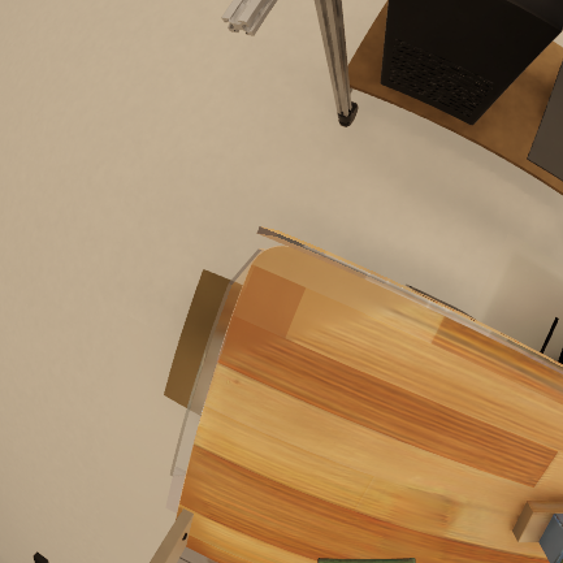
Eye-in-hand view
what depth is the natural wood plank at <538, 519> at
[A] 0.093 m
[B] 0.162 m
B
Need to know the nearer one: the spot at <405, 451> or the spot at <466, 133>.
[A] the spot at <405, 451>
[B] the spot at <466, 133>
A
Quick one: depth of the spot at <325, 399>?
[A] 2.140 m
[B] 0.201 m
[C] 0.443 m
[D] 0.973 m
B
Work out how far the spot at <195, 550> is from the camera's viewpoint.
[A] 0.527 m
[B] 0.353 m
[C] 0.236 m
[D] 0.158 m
C
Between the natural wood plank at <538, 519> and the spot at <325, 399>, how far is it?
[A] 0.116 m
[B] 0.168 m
B
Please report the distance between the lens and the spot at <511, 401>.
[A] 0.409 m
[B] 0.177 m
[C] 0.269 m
B
